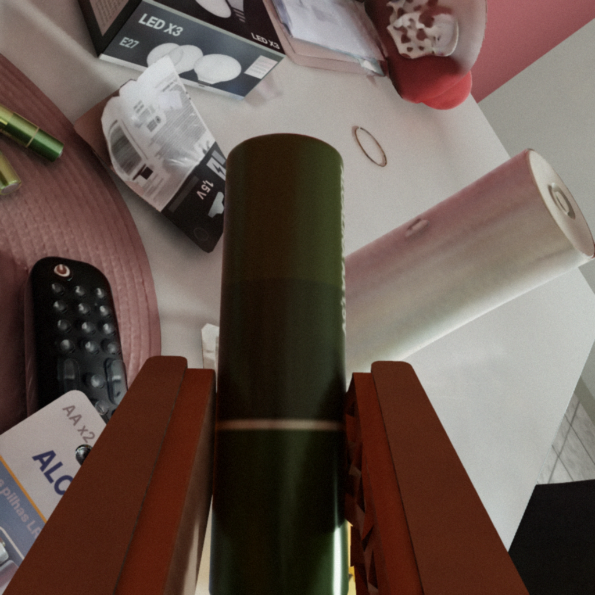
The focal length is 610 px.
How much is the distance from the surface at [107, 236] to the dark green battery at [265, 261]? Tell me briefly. My estimate is 0.333 m.
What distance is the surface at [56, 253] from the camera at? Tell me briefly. Close to 0.343 m.
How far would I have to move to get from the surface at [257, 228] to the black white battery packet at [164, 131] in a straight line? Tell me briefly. They're about 0.387 m apart.
